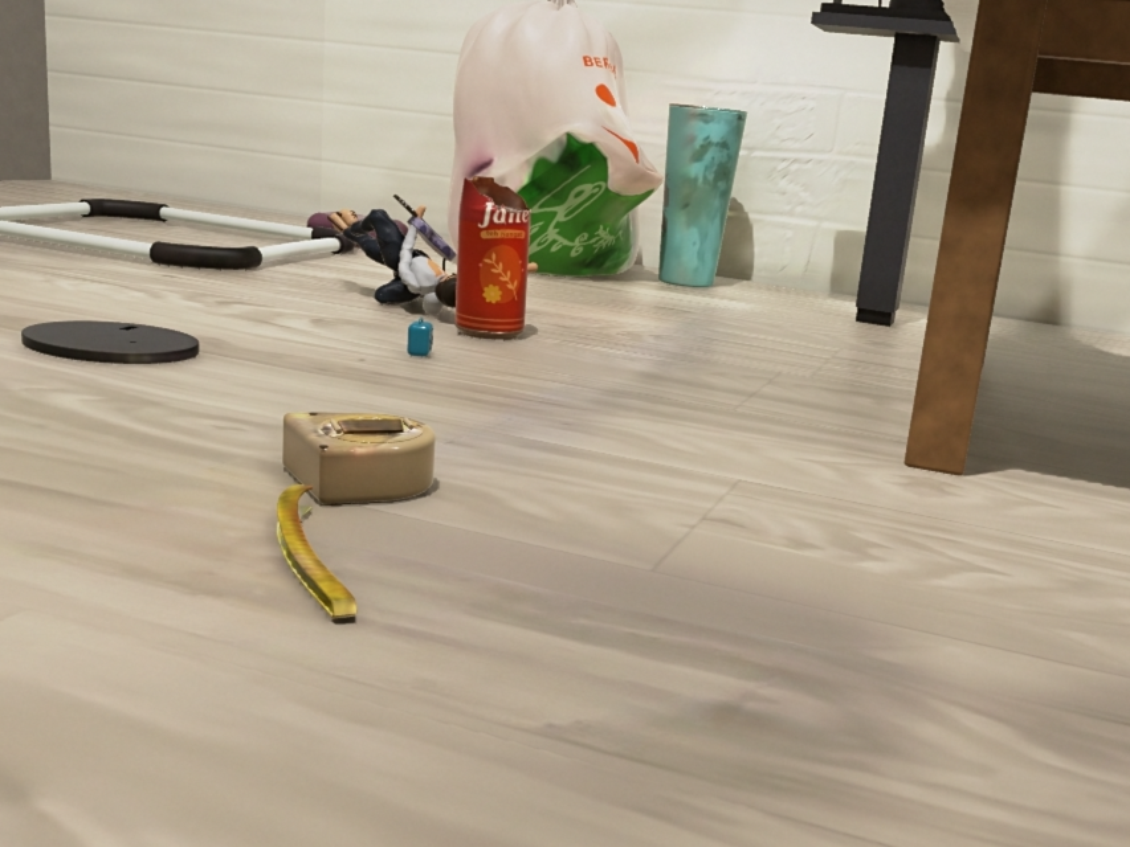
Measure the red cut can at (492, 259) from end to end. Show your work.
True size ≈ 13.4 cm
Opposite edges: (489, 338), (496, 182)
Size in pixels = √((496 − 489)² + (338 − 182)²) = 156 px
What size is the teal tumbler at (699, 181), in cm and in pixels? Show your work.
True size ≈ 20.7 cm
Opposite edges: (688, 287), (708, 107)
Size in pixels = √((708 − 688)² + (287 − 107)²) = 181 px
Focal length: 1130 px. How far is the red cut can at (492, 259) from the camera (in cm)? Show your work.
Depth = focal length × true size / size in pixels = 1130 × 13.4 / 156 = 97.1 cm
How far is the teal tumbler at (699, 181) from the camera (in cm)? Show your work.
Depth = focal length × true size / size in pixels = 1130 × 20.7 / 181 = 129.2 cm
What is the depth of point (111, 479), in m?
0.529
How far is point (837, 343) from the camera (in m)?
1.083
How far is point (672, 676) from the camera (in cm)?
39.8
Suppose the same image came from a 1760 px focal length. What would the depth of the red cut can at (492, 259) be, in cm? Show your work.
Depth = focal length × true size / size in pixels = 1760 × 13.4 / 156 = 151.2 cm
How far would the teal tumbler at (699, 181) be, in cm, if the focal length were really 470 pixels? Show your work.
Depth = focal length × true size / size in pixels = 470 × 20.7 / 181 = 53.8 cm
